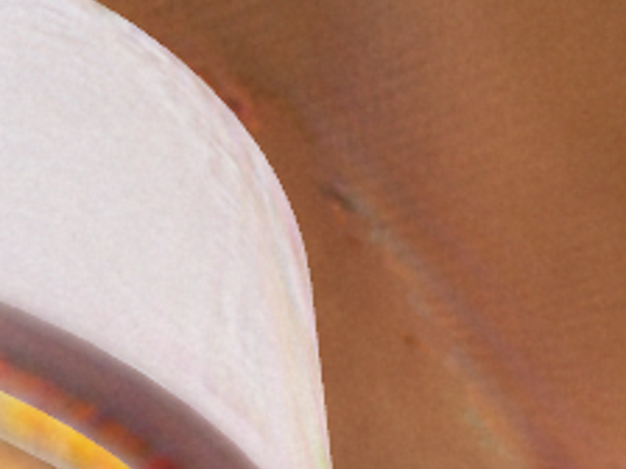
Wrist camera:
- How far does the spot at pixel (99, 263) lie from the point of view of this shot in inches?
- 2.9 in.
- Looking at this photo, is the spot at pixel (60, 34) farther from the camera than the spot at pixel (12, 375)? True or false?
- True.
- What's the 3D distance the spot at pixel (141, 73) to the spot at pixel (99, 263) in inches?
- 1.2 in.
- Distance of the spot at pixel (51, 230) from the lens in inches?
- 2.8 in.
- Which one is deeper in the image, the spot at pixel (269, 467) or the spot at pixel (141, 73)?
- The spot at pixel (141, 73).
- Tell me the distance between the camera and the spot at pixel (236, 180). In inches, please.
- 3.9 in.
